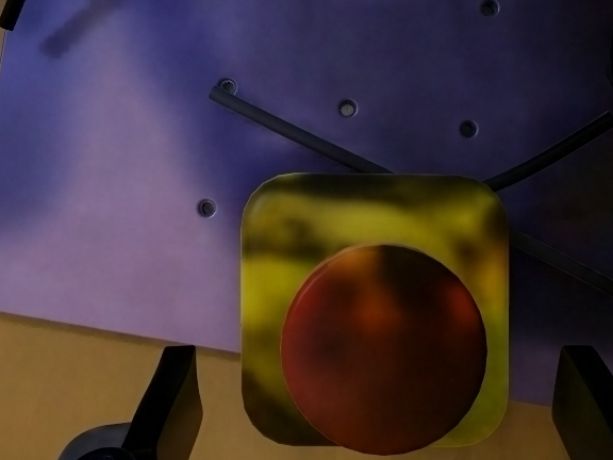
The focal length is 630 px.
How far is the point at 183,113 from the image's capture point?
210 mm

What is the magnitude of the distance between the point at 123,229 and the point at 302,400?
0.12 metres

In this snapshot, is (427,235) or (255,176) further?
(255,176)

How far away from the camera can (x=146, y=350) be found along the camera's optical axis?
0.731ft

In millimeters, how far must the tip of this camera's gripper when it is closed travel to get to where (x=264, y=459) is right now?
81

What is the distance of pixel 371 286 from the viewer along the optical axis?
0.387ft

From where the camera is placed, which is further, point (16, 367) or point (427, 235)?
point (16, 367)

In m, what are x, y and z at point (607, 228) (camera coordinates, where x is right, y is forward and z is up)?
(0.099, 0.205, 0.001)

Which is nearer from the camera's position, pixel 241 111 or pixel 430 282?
pixel 430 282

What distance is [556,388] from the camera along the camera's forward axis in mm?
150

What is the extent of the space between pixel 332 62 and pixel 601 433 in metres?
0.14

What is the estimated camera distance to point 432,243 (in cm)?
15.8

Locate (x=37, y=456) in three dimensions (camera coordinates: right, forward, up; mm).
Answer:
(-93, 225, -79)

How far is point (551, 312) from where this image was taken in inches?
8.12

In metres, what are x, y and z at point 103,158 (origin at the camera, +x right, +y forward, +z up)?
(-0.067, 0.212, 0.024)

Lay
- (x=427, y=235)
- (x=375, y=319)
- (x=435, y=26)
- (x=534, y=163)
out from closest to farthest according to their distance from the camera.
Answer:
1. (x=375, y=319)
2. (x=427, y=235)
3. (x=534, y=163)
4. (x=435, y=26)

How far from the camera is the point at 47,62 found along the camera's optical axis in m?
0.21

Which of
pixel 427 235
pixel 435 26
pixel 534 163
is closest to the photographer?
pixel 427 235

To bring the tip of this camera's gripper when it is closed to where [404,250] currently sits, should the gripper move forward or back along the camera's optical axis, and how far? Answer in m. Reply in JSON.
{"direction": "back", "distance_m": 0.045}

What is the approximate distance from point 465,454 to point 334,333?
0.416 feet

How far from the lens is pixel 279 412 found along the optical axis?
160 millimetres

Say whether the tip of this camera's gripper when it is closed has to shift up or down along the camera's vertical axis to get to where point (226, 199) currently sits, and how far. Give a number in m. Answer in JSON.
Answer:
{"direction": "up", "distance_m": 0.042}

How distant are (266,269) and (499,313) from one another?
6.0 centimetres

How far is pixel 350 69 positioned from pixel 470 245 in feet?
0.26

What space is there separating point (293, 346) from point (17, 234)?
134 mm

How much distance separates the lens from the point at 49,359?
0.22 m

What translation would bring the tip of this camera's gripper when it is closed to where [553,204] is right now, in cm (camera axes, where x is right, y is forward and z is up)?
(6.5, 4.1, 4.0)
